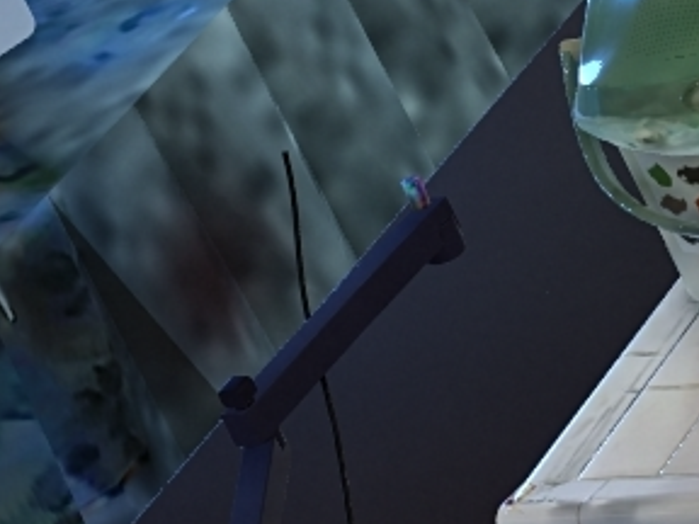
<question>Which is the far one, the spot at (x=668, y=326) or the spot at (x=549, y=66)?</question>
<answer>the spot at (x=549, y=66)</answer>
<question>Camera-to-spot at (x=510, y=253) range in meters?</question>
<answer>approx. 3.73 m</answer>
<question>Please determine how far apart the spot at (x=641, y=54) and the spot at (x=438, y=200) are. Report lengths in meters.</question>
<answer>approx. 0.17 m</answer>
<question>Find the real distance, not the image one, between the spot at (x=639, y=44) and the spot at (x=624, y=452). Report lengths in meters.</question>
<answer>approx. 0.28 m</answer>
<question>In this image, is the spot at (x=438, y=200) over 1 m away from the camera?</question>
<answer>yes</answer>
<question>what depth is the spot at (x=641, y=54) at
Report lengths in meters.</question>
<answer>approx. 2.86 m</answer>
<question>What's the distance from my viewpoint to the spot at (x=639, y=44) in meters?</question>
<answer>approx. 2.87 m</answer>
